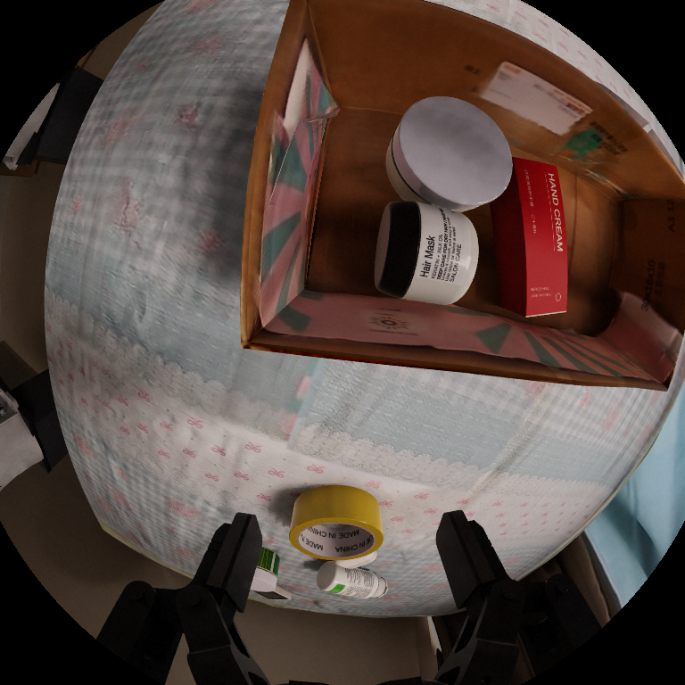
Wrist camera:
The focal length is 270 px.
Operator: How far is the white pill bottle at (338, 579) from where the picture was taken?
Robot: 25.5 cm
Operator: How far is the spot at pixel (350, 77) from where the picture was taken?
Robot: 9.9 cm
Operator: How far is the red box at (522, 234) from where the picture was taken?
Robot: 12.3 cm
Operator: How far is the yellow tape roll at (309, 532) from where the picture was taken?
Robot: 24.0 cm
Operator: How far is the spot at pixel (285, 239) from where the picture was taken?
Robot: 10.7 cm
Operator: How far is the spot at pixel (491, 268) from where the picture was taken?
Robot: 16.2 cm
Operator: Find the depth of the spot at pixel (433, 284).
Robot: 12.0 cm
